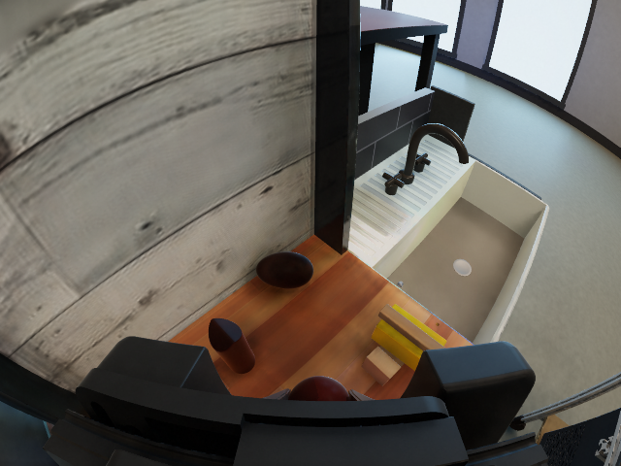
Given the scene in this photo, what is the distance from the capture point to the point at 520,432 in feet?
1.901

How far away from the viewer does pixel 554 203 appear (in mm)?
1236

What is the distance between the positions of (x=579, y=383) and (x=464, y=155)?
1003mm

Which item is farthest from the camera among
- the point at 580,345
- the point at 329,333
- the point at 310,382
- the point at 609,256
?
the point at 609,256

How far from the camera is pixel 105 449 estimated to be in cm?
2.9

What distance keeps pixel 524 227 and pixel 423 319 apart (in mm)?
362

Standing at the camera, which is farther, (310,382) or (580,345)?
(580,345)

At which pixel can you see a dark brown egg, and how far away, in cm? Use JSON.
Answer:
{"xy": [293, 270], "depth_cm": 29.0}

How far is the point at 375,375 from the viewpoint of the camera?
244mm

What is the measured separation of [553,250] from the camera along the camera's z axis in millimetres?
1023

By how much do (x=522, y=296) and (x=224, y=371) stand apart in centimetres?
107.1

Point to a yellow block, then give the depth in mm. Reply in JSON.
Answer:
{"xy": [379, 335], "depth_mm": 247}

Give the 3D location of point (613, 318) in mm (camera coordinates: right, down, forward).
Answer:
(1304, 369, 770)

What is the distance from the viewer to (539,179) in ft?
4.507

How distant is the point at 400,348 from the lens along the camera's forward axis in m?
0.234

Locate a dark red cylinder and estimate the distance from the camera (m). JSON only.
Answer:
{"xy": [241, 356], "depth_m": 0.222}

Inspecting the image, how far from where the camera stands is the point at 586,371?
658mm

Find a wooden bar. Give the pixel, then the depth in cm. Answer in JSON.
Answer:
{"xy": [415, 338], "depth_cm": 22.4}

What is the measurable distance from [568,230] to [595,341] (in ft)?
1.983

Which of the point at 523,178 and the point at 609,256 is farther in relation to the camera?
the point at 523,178

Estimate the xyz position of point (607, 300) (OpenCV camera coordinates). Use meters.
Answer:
(1.321, 0.299, 0.831)

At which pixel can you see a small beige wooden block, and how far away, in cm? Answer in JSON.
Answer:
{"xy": [387, 369], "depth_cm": 22.8}
